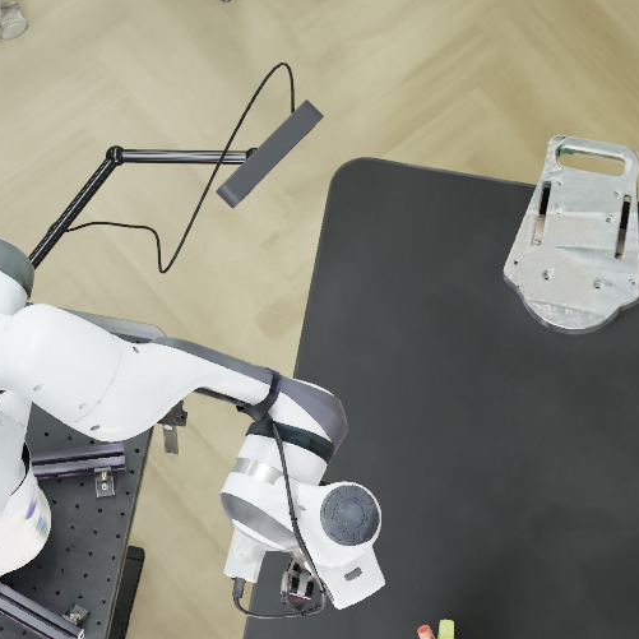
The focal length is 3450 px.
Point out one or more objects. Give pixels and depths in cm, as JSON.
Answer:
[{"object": "silver metal plate", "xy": [566, 295], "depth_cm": 462.7}]

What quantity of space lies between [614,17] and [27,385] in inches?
85.57

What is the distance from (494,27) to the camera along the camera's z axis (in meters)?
5.640

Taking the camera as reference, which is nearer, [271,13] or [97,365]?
[97,365]

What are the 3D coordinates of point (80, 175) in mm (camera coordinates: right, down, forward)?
(-381, -230, 5516)

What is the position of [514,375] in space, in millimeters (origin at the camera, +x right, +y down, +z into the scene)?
(260, 75, 4601)

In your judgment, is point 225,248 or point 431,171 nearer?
point 431,171

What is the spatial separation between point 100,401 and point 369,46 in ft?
6.553

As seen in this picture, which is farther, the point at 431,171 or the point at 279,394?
the point at 431,171

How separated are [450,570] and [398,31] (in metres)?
1.394

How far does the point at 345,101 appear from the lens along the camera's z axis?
5.580 m

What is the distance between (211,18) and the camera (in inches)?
221.79

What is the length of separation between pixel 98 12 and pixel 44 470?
1383 mm

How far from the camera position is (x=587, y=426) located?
15.008 feet

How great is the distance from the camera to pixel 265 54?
18.406ft

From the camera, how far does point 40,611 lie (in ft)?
14.304

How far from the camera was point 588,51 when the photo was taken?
5.626 m

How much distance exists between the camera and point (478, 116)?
18.289 feet
